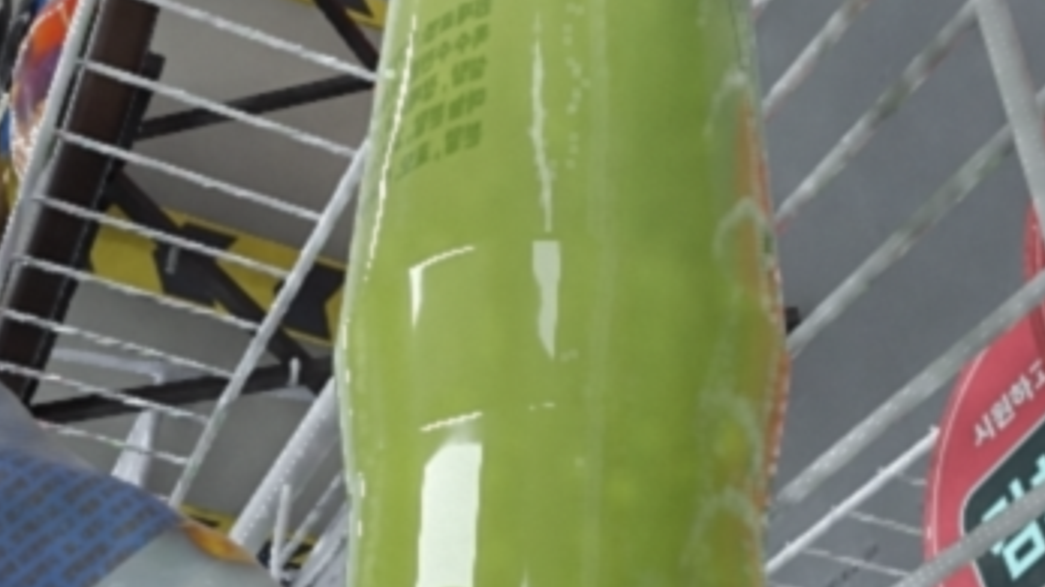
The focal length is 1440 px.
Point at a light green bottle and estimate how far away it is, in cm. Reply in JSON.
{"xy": [639, 371], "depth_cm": 10.7}
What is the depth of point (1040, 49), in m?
1.209
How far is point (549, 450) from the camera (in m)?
0.103
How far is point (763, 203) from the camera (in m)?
0.128
